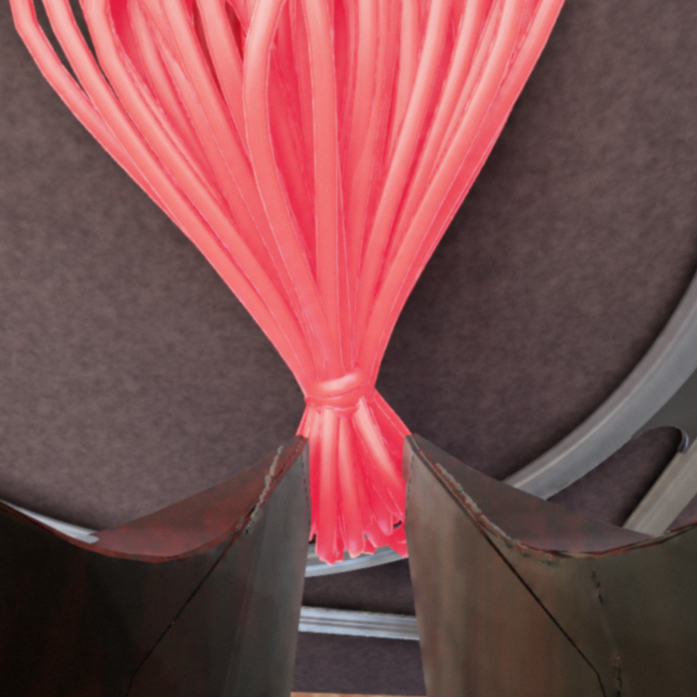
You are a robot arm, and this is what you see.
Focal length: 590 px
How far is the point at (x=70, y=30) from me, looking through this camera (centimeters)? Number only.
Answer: 9.5
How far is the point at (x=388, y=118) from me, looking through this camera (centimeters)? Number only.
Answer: 10.2
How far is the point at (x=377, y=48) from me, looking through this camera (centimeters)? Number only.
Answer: 9.6
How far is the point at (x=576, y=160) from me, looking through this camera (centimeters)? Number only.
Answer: 13.4
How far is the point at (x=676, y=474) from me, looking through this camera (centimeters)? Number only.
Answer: 18.0
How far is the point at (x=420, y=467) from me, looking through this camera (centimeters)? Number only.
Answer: 9.3
